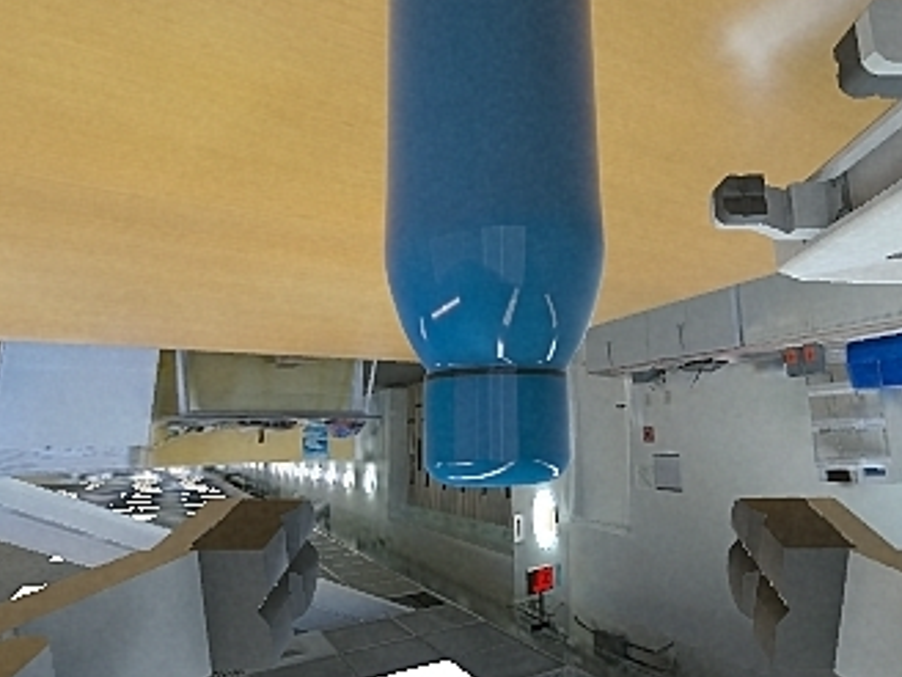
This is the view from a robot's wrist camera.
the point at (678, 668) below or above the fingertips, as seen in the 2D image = Below
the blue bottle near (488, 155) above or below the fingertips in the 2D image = Above
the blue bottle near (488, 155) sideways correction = Left 0.9 cm
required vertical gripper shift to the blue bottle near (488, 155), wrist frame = Up 6.8 cm
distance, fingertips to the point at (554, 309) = 6.8 cm
